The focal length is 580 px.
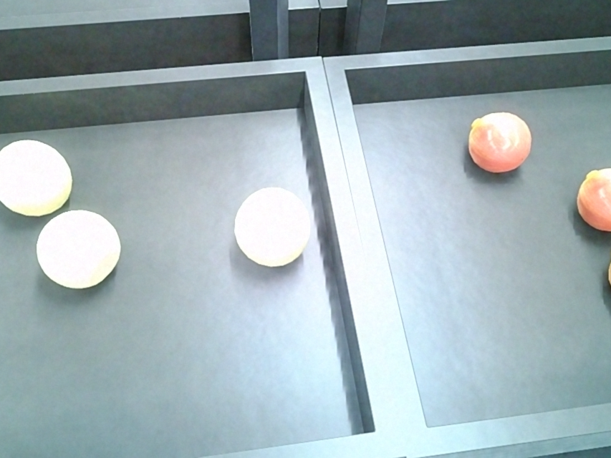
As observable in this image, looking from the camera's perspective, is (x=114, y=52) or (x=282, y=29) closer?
(x=282, y=29)

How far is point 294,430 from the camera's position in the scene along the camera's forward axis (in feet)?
1.901

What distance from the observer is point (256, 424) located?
0.582 meters

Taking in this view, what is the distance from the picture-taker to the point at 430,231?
70.4cm

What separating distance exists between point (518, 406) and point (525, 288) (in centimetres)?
13.8

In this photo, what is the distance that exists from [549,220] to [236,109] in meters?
0.429

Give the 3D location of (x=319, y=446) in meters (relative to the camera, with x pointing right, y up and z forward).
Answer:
(0.013, -0.190, 0.507)

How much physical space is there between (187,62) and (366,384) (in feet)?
1.834

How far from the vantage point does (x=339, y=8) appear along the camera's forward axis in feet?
2.670

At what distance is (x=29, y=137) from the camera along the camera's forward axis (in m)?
0.765

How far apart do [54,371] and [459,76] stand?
61.6cm

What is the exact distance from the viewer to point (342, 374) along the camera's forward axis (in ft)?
2.000

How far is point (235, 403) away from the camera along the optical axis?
0.592 m

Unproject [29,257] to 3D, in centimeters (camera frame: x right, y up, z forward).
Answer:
(-31.9, -3.3, 67.3)

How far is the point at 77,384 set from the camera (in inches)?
23.56

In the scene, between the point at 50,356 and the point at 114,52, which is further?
the point at 114,52

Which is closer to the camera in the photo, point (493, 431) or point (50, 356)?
point (493, 431)

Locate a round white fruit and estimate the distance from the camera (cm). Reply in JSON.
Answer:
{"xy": [273, 214], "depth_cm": 61.5}
